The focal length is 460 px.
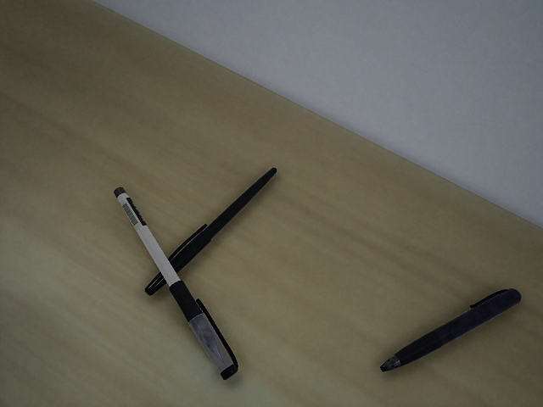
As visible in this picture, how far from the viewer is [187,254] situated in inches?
12.30

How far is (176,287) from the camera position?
28.8 centimetres

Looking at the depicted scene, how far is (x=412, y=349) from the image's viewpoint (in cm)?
29.8

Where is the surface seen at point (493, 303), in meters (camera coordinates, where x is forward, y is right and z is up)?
(0.331, 0.161, -0.072)

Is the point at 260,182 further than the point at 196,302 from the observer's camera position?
Yes

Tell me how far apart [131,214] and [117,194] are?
0.02 m

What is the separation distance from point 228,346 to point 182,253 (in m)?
0.07

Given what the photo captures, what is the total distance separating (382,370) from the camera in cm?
29.2

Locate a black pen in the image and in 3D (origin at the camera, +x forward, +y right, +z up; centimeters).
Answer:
[213, 227], at (33.1, -4.2, -1.8)

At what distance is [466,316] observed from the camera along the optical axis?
320 millimetres

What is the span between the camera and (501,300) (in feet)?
1.09

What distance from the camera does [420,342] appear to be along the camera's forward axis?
0.992ft

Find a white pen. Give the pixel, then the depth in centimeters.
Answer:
[185,299], 28.5 centimeters

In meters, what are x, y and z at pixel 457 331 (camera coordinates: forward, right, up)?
(0.312, 0.127, -0.088)

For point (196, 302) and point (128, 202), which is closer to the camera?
point (196, 302)

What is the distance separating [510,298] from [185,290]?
0.24 m

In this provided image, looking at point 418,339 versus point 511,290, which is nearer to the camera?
point 418,339

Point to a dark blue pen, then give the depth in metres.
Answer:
[484, 309], 0.327 metres

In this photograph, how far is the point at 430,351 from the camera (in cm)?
30.2
